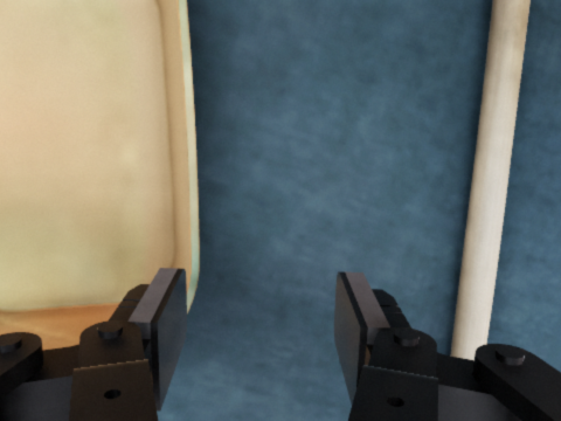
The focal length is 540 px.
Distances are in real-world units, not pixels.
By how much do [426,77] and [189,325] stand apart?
155mm

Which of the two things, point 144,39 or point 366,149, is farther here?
point 366,149

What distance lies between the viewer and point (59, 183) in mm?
223

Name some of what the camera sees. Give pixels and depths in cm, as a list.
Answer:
- wooden drumstick (504, 80): 23.5 cm

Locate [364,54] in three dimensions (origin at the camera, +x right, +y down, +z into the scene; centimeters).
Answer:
(3.7, -6.9, 24.2)

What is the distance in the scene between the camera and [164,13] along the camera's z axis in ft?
0.697

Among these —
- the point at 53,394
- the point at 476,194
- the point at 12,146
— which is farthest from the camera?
the point at 476,194

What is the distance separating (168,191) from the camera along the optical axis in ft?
0.750

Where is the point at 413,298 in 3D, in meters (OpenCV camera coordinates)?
(0.062, 0.042, 0.257)

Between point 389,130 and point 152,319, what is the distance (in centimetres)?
16.2

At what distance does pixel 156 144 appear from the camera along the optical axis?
8.88 inches

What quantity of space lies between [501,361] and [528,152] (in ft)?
0.584

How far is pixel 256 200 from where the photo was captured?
243mm

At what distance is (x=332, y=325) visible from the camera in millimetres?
254

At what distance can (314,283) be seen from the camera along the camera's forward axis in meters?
0.251

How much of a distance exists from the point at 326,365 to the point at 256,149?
4.21 inches

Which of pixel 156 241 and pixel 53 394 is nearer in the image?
pixel 53 394

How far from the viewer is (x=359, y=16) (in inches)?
9.43
